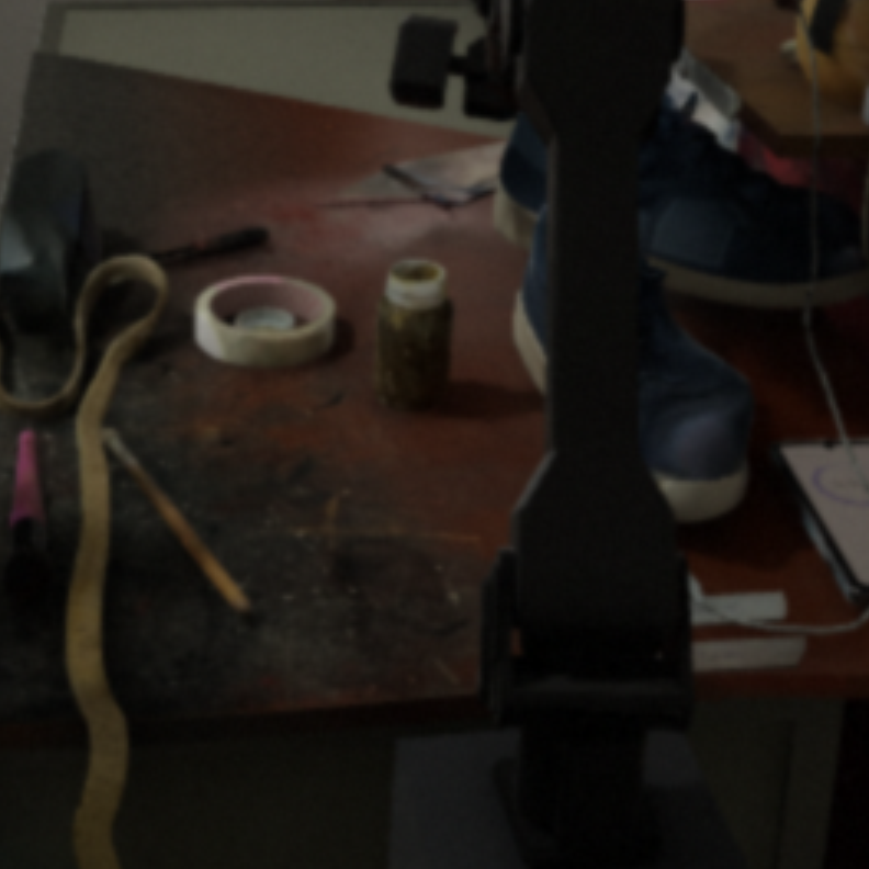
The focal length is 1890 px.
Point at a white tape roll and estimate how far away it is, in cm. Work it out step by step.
Location: (281, 340)
Opposite edges: (198, 322), (335, 322)
Apparent span = 335 - 198 = 137 px
Real span ≈ 9.1 cm
Distance = focal length · real span / apparent span = 1890 · 9.1 / 137 = 125.5 cm
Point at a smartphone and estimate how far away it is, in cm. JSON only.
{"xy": [857, 525], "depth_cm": 108.9}
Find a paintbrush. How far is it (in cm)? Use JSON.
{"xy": [225, 590], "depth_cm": 99.8}
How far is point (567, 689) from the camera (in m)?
0.81
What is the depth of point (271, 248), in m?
1.42
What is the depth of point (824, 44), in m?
1.23
